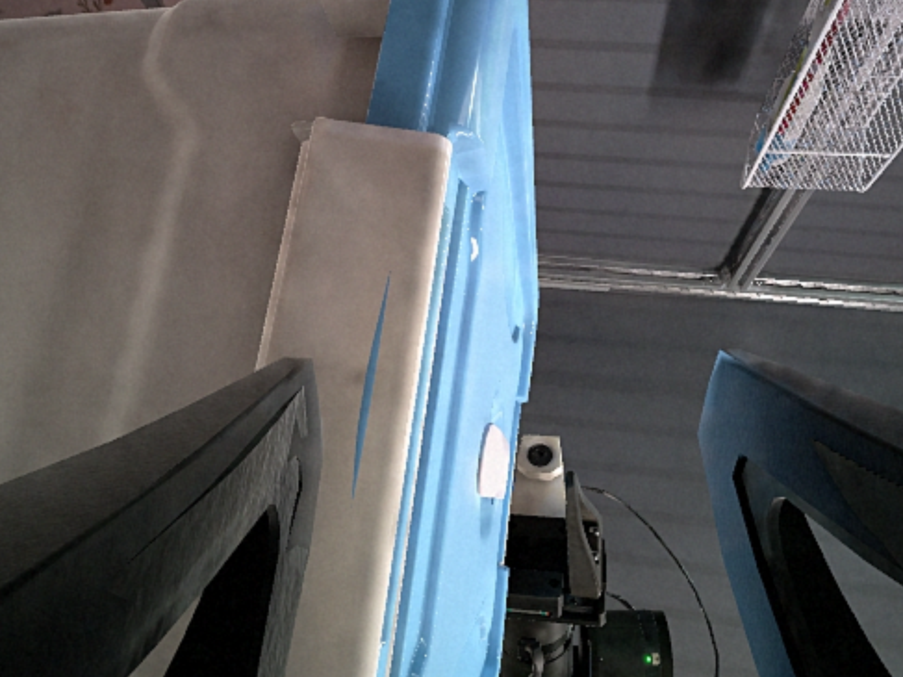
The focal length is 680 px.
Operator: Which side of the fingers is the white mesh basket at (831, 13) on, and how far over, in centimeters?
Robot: right by 22.3
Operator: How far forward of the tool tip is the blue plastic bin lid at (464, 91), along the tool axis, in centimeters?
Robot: 5.4
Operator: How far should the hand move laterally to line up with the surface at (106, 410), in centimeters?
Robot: left by 7.6
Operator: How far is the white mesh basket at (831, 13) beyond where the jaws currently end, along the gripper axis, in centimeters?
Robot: 39.0
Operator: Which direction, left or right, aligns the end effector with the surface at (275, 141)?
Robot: left
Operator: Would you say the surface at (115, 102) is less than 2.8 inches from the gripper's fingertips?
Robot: No.
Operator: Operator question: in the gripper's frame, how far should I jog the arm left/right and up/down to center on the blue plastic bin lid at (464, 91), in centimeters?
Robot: left by 0.6, then up by 2.8
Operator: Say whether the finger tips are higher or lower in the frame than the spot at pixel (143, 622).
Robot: Higher.
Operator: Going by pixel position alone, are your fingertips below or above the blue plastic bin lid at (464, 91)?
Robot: Below.
